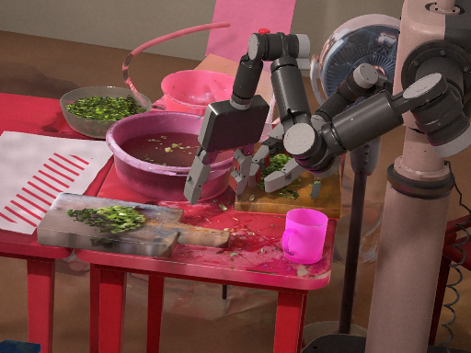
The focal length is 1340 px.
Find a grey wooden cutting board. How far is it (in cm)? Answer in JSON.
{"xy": [158, 239], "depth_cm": 299.9}
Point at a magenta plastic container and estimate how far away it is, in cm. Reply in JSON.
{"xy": [307, 244], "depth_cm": 298.9}
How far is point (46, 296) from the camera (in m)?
3.142
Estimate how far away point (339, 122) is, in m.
2.750
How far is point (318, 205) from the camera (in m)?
3.230
